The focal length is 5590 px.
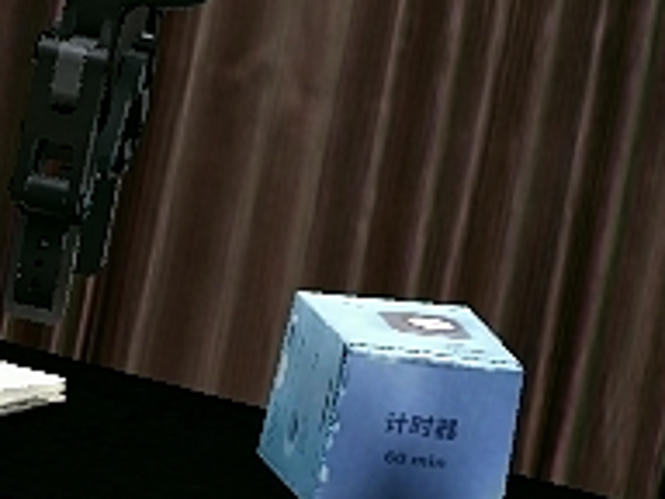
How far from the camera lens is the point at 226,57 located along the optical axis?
2.725 metres

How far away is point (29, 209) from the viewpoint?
196.7 cm

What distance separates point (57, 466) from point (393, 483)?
131 millimetres

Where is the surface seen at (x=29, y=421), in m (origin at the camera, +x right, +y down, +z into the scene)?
(-0.122, 0.069, 2.243)

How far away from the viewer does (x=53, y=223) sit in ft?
6.474

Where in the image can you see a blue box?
[413,403]

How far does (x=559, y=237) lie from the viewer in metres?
2.702

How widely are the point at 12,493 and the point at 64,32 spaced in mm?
232

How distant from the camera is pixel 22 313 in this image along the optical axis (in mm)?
1989

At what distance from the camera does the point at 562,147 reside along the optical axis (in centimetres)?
269.6

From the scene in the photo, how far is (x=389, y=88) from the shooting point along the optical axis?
2710mm

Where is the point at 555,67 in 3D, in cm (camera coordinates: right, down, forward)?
(10.8, -8.8, 269.1)

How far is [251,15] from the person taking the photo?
272.0cm
